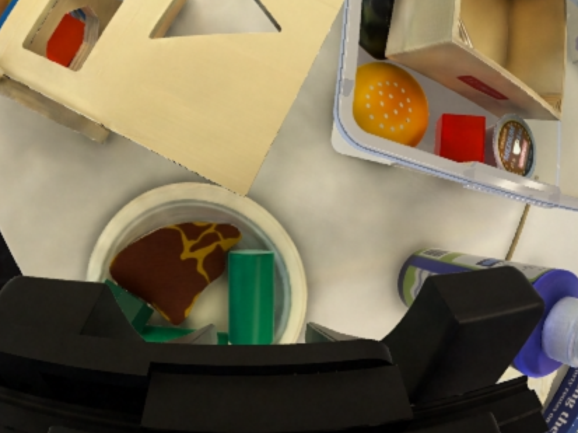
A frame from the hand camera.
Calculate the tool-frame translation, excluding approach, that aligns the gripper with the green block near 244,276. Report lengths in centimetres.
0.9 cm to the left; 1.7 cm down.
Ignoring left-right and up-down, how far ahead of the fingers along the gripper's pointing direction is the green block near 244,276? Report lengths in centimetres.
About 5.7 cm.
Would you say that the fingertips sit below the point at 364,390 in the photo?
No.
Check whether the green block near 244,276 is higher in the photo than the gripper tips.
Yes.
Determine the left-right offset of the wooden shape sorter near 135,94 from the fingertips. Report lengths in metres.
0.047 m to the left.
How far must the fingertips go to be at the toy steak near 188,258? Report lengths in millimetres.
About 92 mm.
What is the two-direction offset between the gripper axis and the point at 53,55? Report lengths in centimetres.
12.1 cm to the left; 11.3 cm up.
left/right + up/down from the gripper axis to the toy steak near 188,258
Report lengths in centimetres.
4.6 cm to the left; 2.1 cm down.
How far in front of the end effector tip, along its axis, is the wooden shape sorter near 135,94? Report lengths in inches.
About 0.7 in.
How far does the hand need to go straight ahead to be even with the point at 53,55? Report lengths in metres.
About 0.089 m.
